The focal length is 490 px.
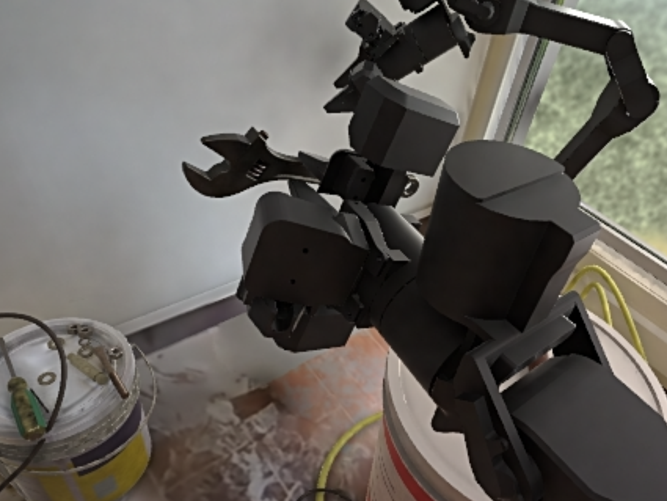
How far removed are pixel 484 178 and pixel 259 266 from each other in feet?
0.402

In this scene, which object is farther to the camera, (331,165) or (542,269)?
(331,165)

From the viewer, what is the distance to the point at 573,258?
17.5cm

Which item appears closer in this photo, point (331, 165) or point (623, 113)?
point (331, 165)

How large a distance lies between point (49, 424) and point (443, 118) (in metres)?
0.561

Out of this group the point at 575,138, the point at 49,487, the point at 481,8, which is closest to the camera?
the point at 481,8

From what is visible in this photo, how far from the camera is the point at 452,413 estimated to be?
0.794 ft

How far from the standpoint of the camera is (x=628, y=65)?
632mm

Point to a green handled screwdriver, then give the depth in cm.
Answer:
[30,424], 57.5 cm

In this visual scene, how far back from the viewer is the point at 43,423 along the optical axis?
0.584 metres

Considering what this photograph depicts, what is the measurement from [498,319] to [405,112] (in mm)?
119

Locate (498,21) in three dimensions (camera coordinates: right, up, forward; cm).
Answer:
(21.8, 29.2, 63.9)

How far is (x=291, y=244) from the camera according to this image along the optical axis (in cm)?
25.3

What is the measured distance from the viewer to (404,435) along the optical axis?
0.448m

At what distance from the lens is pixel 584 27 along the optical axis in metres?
0.629

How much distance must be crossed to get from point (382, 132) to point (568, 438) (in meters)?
0.175

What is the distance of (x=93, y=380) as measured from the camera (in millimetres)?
645

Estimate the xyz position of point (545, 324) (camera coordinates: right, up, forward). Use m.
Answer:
(0.097, -0.033, 0.209)

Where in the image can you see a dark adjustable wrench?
[250, 167]
